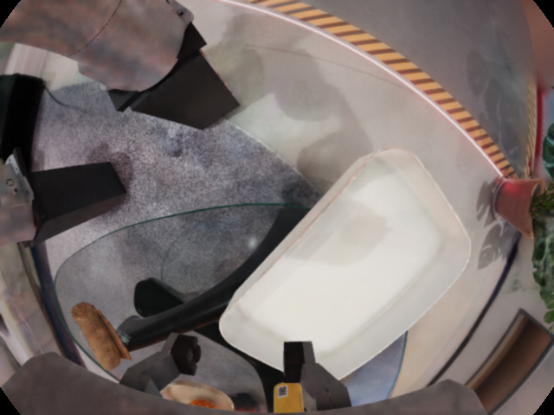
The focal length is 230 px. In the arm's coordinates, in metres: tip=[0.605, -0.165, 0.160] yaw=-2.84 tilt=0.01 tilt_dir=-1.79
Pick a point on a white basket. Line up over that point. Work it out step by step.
White basket: at (359, 259)
Where the gripper would land: (262, 224)
Offset right in the picture ≈ 0.152 m
Offset up in the picture ≈ -0.061 m
Picture right, in the arm's axes = (cos(yaw), sin(yaw)) = (cos(-2.84), sin(-2.84)) = (-0.955, -0.297)
Picture up, in the arm's axes = (-sin(yaw), cos(yaw)) = (0.297, -0.955)
Move = offset right × picture right + offset up × picture up = 0.152 × (-0.955, -0.297) + (-0.061) × (0.297, -0.955) = (-0.163, 0.013) m
Target = tip + move = (0.605, -0.165) + (-0.163, 0.013) = (0.442, -0.152) m
Distance to move = √((-0.163)² + 0.013²) = 0.164 m
Lined up before the move (within 0.02 m)? 0.164 ≥ 0.02, so no
